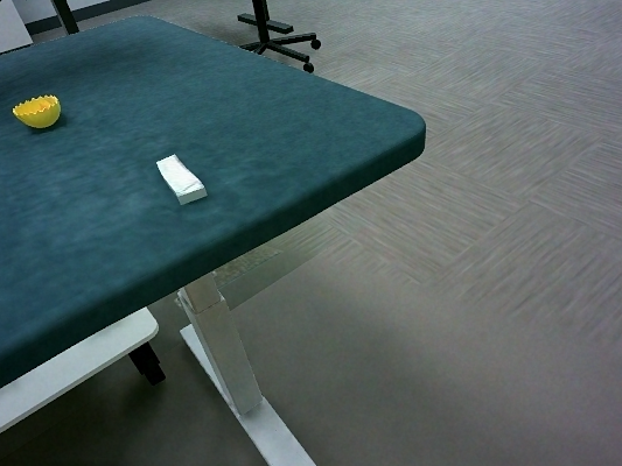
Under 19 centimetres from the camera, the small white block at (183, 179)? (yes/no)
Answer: no
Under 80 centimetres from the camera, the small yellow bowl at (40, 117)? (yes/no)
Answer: yes
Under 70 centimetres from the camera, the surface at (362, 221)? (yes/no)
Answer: no
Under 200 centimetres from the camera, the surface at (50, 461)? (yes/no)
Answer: yes
